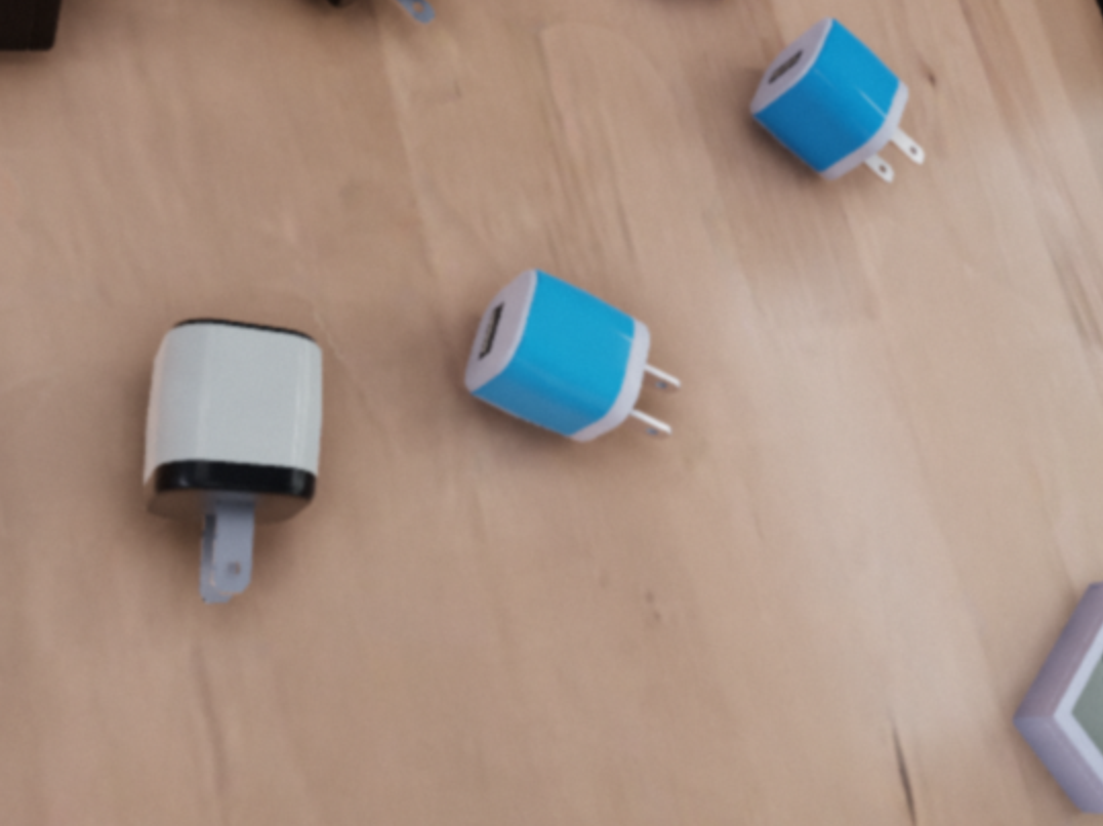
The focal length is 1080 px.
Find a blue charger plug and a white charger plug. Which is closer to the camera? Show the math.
Blue charger plug: pixel (554, 331), depth ≈ 23.3 cm
White charger plug: pixel (224, 410), depth ≈ 19.1 cm
Compare the depths: 19.1 < 23.3
Answer: white charger plug
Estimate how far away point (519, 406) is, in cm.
24.3
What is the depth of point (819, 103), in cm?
30.6
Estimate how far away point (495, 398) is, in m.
0.242
